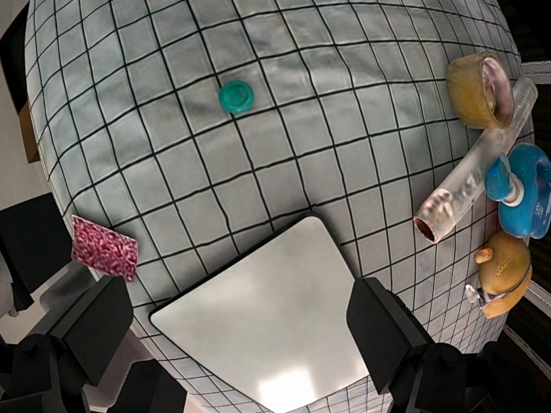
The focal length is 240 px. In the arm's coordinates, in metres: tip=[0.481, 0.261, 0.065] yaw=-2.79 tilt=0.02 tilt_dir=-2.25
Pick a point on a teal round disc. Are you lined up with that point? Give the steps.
Teal round disc: at (237, 102)
Spot straight below the gripper: (242, 207)
Error right in the picture ≈ -0.004 m
Error up in the picture ≈ 0.091 m
Picture right, in the arm's axes = (cos(yaw), sin(yaw)) = (cos(-2.79), sin(-2.79)) = (-0.939, -0.344)
Picture up, in the arm's axes = (-sin(yaw), cos(yaw)) = (0.344, -0.939)
Move = error right × picture right + error up × picture up = -0.004 × (-0.939, -0.344) + 0.091 × (0.344, -0.939) = (0.035, -0.084) m
New position = tip + move = (0.481, 0.261) + (0.035, -0.084) = (0.516, 0.177) m
Length of the move = √(0.035² + (-0.084)²) = 0.091 m
Lined up (within 0.02 m)? 0.091 ≥ 0.02, so no
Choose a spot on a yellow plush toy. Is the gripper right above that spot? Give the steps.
Yellow plush toy: at (511, 273)
Spot straight below the gripper: (242, 207)
Error right in the picture ≈ 0.355 m
Error up in the picture ≈ -0.063 m
Picture right, in the arm's axes = (cos(yaw), sin(yaw)) = (cos(-2.79), sin(-2.79)) = (-0.939, -0.344)
Picture up, in the arm's axes = (-sin(yaw), cos(yaw)) = (0.344, -0.939)
Move = error right × picture right + error up × picture up = 0.355 × (-0.939, -0.344) + (-0.063) × (0.344, -0.939) = (-0.355, -0.063) m
New position = tip + move = (0.481, 0.261) + (-0.355, -0.063) = (0.126, 0.198) m
Length of the move = √((-0.355)² + (-0.063)²) = 0.361 m
Lined up (within 0.02 m)? 0.361 ≥ 0.02, so no
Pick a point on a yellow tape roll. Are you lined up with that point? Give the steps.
Yellow tape roll: at (466, 91)
Spot straight below the gripper: (242, 207)
Error right in the picture ≈ 0.228 m
Error up in the picture ≈ 0.138 m
Picture right, in the arm's axes = (cos(yaw), sin(yaw)) = (cos(-2.79), sin(-2.79)) = (-0.939, -0.344)
Picture up, in the arm's axes = (-sin(yaw), cos(yaw)) = (0.344, -0.939)
Move = error right × picture right + error up × picture up = 0.228 × (-0.939, -0.344) + 0.138 × (0.344, -0.939) = (-0.167, -0.208) m
New position = tip + move = (0.481, 0.261) + (-0.167, -0.208) = (0.314, 0.053) m
Length of the move = √((-0.167)² + (-0.208)²) = 0.267 m
Lined up (within 0.02 m)? 0.267 ≥ 0.02, so no
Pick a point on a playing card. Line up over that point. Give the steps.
Playing card: at (115, 254)
Spot straight below the gripper: (242, 207)
Error right in the picture ≈ -0.137 m
Error up in the picture ≈ -0.049 m
Picture right, in the arm's axes = (cos(yaw), sin(yaw)) = (cos(-2.79), sin(-2.79)) = (-0.939, -0.344)
Picture up, in the arm's axes = (-sin(yaw), cos(yaw)) = (0.344, -0.939)
Move = error right × picture right + error up × picture up = -0.137 × (-0.939, -0.344) + (-0.049) × (0.344, -0.939) = (0.112, 0.093) m
New position = tip + move = (0.481, 0.261) + (0.112, 0.093) = (0.593, 0.354) m
Length of the move = √(0.112² + 0.093²) = 0.146 m
Lined up before the move (within 0.02 m)? 0.146 ≥ 0.02, so no
